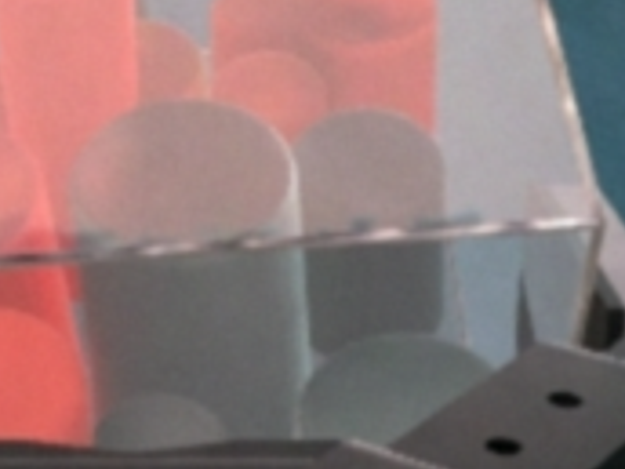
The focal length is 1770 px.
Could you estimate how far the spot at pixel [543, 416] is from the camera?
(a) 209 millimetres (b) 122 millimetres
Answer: b
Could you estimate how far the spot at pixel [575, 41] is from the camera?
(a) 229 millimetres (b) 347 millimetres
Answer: b
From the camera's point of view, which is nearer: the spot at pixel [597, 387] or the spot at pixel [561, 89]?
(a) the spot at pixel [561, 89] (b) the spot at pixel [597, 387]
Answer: b
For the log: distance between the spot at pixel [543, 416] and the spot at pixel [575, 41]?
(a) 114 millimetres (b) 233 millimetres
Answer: b
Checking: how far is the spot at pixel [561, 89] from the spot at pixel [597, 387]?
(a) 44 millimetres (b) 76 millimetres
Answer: a
